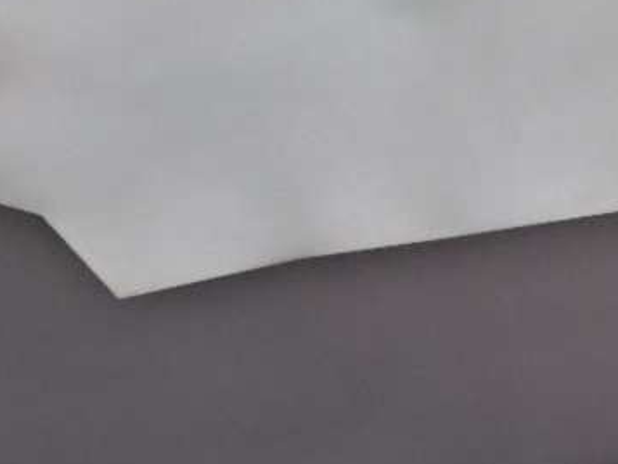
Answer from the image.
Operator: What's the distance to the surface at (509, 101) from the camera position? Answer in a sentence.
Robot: The surface at (509, 101) has a depth from the camera of 15.9 cm.
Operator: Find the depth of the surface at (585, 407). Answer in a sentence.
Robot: The distance from the camera to the surface at (585, 407) is 20.0 cm.
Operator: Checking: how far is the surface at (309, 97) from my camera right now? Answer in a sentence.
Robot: The camera sees the surface at (309, 97) at a depth of 15.8 cm.
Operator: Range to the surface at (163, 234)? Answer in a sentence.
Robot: Seen from the camera, the surface at (163, 234) lies at a depth of 16.9 cm.
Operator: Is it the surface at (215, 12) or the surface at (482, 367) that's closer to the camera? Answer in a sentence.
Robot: Measured from the camera, the closer of the surface at (215, 12) and the surface at (482, 367) is the surface at (215, 12).
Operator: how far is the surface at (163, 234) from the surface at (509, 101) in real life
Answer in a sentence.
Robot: The straight-line distance between the surface at (509, 101) and the surface at (163, 234) is 4.6 cm.
